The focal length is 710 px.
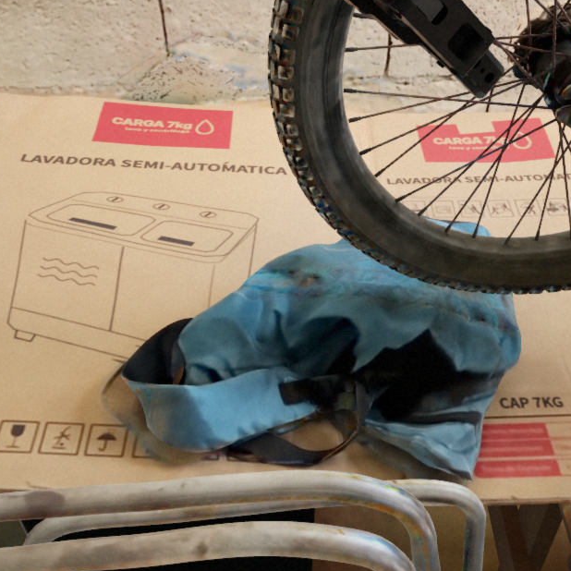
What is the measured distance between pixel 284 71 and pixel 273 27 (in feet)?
0.117

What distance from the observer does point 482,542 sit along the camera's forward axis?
0.755 metres

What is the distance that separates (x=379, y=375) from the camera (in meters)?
0.810

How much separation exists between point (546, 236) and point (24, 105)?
3.320 feet

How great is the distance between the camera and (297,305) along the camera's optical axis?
2.845ft

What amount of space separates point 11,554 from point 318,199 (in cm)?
39.6

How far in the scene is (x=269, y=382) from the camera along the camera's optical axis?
81.9cm

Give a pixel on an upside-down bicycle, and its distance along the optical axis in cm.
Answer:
(567, 40), 62.3 cm

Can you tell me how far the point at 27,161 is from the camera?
1.212 metres

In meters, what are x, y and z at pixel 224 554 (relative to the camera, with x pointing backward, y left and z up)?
(-0.483, 0.042, -0.184)

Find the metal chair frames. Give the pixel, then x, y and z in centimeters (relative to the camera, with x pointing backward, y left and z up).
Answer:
[359, 547], at (-47.6, -5.0, -17.7)

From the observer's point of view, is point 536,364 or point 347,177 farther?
point 536,364

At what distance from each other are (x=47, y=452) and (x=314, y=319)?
0.336 metres

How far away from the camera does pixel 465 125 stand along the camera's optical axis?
1349 millimetres

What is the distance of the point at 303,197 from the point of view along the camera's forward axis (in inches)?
46.35

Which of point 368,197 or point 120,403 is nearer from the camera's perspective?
point 368,197

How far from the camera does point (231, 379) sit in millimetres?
803

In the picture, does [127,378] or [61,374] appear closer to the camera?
[127,378]

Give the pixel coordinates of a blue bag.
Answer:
(303, 307)

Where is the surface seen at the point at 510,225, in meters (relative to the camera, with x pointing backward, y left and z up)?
(-1.141, -0.361, 0.095)
